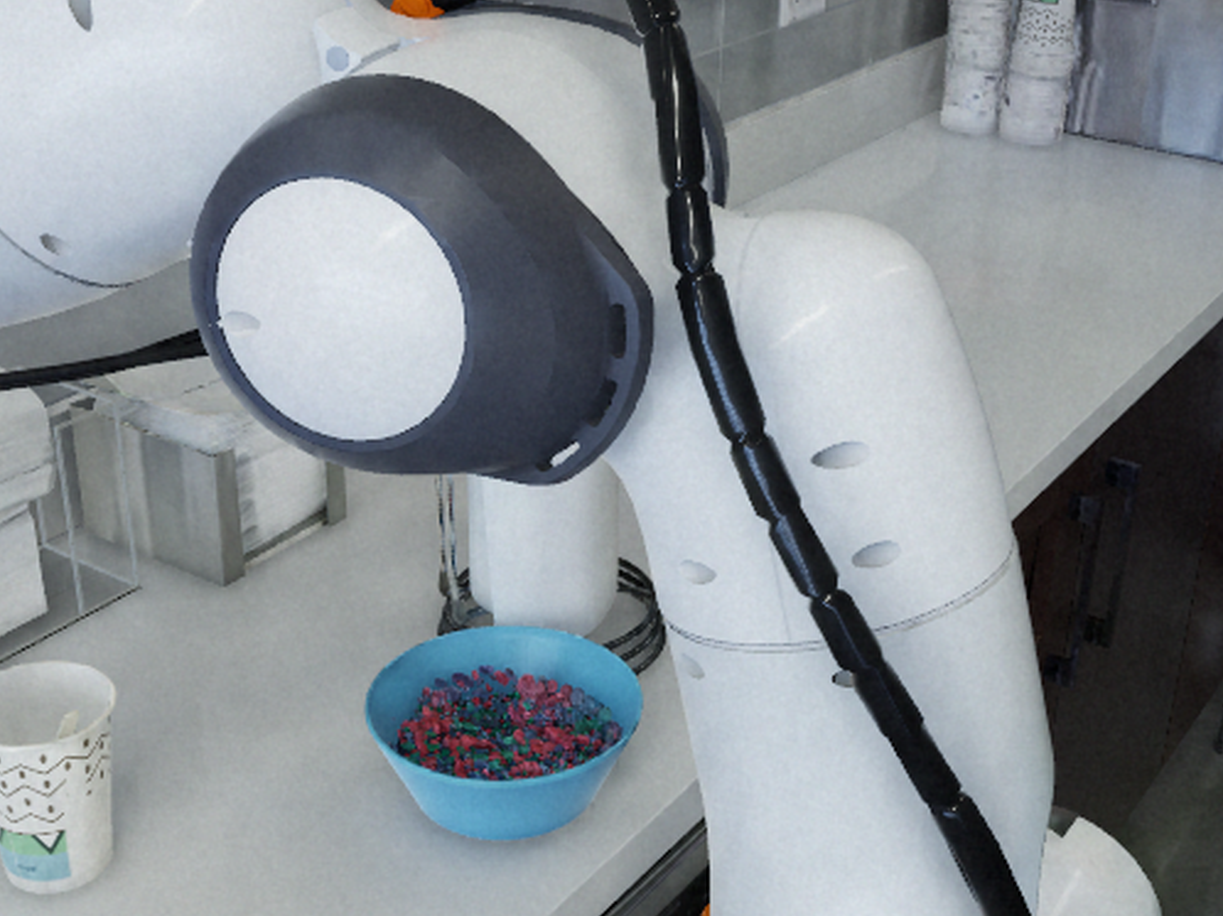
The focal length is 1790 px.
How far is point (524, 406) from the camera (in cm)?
45.3
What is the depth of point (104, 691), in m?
1.058
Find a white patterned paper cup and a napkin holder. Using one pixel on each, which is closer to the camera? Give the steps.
White patterned paper cup: at (18, 737), depth ≈ 107.4 cm
Napkin holder: at (182, 531), depth ≈ 137.4 cm
Compare the depths: 107.4 < 137.4
Answer: white patterned paper cup
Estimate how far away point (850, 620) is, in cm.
46.5
